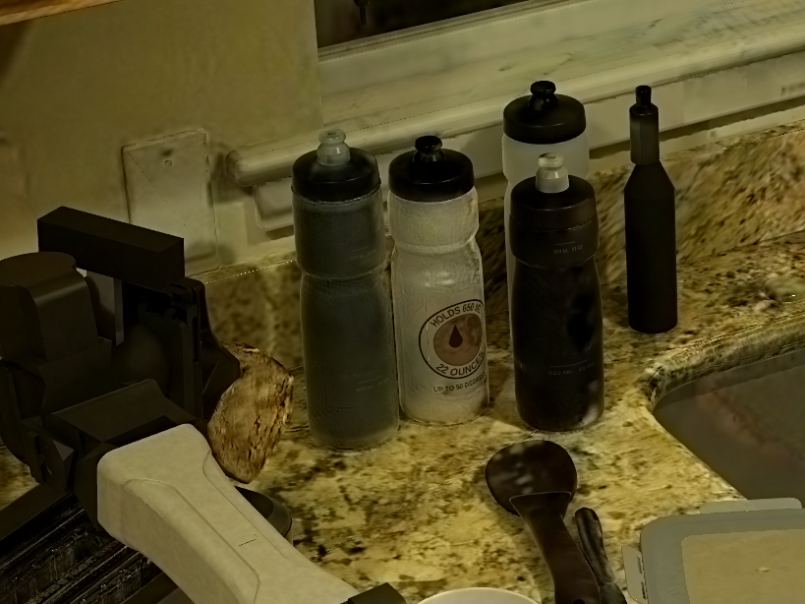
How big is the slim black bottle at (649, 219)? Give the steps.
Real size ≈ 21.7 cm
Opposite edges: (646, 85), (652, 333)
Size in the image = √((652 - 646)² + (333 - 85)²) = 248 px
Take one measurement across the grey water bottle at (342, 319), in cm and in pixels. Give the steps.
Real size ≈ 7.2 cm
Opposite edges: (300, 323), (392, 316)
Size in the image = √((392 - 300)² + (323 - 316)²) = 92 px
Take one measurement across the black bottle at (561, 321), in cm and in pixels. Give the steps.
Real size ≈ 7.2 cm
Opposite edges: (511, 324), (602, 320)
Size in the image = √((602 - 511)² + (324 - 320)²) = 91 px
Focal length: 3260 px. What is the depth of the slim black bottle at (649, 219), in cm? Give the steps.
Distance from the camera = focal length · real size / size in the image = 3260 · 21.7 / 248 = 285.2 cm
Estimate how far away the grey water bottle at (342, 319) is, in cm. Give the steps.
Distance from the camera = focal length · real size / size in the image = 3260 · 7.2 / 92 = 255.1 cm
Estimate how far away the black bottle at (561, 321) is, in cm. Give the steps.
Distance from the camera = focal length · real size / size in the image = 3260 · 7.2 / 91 = 257.9 cm
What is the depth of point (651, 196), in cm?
270.0
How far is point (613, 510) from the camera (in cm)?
251.2
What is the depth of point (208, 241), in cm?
264.8
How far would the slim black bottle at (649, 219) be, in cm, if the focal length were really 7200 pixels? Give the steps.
Distance from the camera = focal length · real size / size in the image = 7200 · 21.7 / 248 = 630.0 cm
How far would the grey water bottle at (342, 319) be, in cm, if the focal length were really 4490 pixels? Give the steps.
Distance from the camera = focal length · real size / size in the image = 4490 · 7.2 / 92 = 351.4 cm
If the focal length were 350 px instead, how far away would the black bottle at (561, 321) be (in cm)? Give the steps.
Distance from the camera = focal length · real size / size in the image = 350 · 7.2 / 91 = 27.7 cm
